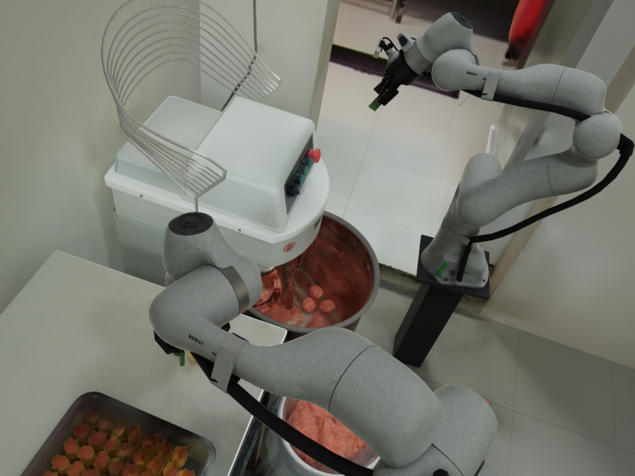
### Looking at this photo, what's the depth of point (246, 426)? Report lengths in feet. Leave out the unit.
3.7

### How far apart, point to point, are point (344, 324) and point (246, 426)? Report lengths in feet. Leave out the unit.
1.6

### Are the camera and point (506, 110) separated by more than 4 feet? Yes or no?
yes

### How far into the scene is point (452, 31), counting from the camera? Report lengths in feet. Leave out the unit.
4.7

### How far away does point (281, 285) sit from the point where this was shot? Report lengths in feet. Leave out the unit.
6.0

